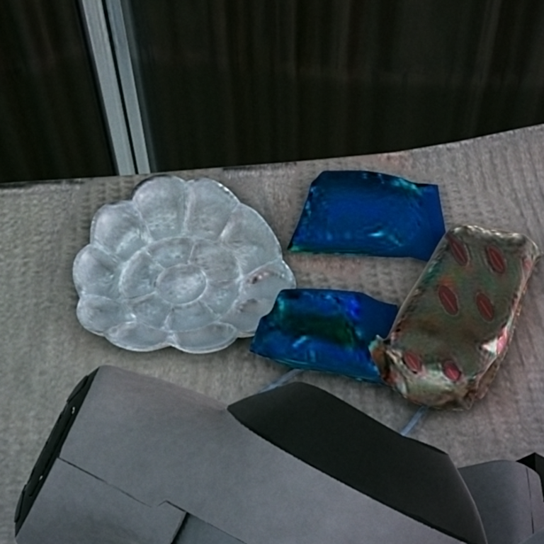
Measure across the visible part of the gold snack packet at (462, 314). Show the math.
Physical span ≈ 8.1 cm
Opposite edges: (416, 282), (508, 346)
Apparent span = √((508 - 416)² + (346 - 282)²) = 112 px
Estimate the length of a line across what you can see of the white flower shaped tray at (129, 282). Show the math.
Physical span ≈ 16.7 cm
Opposite edges: (74, 259), (288, 267)
Apparent span = √((288 - 74)² + (267 - 259)²) = 214 px
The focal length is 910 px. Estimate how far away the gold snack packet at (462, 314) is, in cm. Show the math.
Depth = focal length × physical span / apparent span = 910 × 8.1 / 112 = 65.8 cm
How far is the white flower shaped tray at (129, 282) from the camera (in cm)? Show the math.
Depth = focal length × physical span / apparent span = 910 × 16.7 / 214 = 71.0 cm
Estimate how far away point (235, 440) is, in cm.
27.5
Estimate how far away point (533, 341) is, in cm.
67.5
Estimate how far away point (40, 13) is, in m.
1.047
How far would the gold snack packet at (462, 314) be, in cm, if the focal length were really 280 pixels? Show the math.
Depth = focal length × physical span / apparent span = 280 × 8.1 / 112 = 20.2 cm
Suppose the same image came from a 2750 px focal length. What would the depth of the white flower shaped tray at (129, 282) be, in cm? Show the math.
Depth = focal length × physical span / apparent span = 2750 × 16.7 / 214 = 214.6 cm
